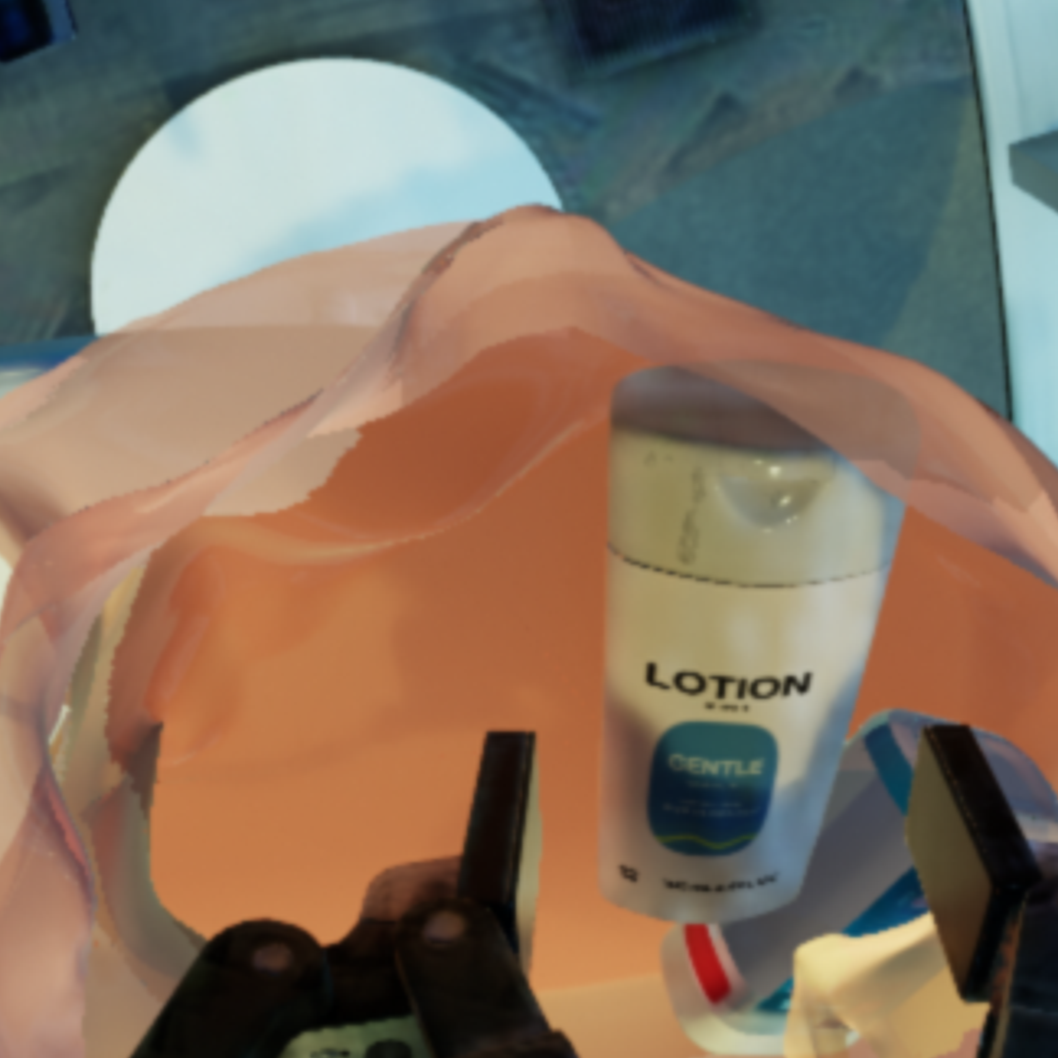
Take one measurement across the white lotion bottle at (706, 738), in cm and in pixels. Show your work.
Physical size: about 4.4 cm
Endpoints: (600, 732), (845, 746)
Apparent size = sqrt((845 - 600)^2 + (746 - 732)^2) = 245 px
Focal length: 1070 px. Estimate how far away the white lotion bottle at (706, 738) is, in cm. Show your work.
Depth = focal length * physical size / apparent size = 1070 * 4.4 / 245 = 19.2 cm
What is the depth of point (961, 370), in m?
1.51
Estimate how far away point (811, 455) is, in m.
0.14
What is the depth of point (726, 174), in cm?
126.0
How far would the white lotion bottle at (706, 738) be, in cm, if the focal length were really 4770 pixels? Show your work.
Depth = focal length * physical size / apparent size = 4770 * 4.4 / 245 = 85.7 cm
